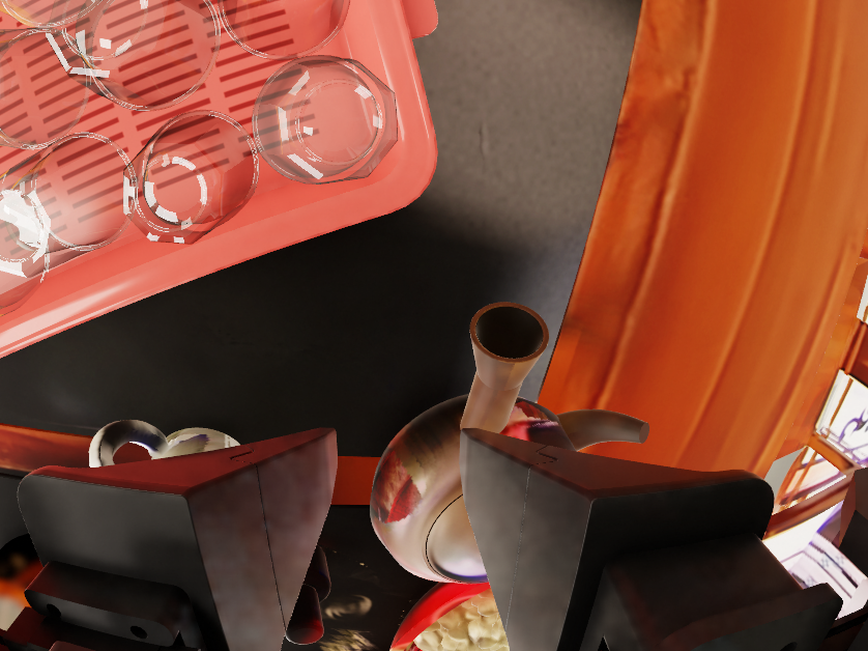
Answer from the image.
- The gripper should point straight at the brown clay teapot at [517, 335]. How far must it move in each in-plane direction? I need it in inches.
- 1.7 inches to the right and 0.3 inches up
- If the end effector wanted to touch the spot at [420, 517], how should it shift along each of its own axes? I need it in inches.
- 0.3 inches to the right, 3.4 inches down and 3.4 inches forward
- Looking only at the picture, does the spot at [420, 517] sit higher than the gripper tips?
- No
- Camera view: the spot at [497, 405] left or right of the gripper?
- Right
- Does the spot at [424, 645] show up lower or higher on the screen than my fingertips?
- Lower
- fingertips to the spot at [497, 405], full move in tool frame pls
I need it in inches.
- 1.5 inches to the right, 0.9 inches down and 2.8 inches forward
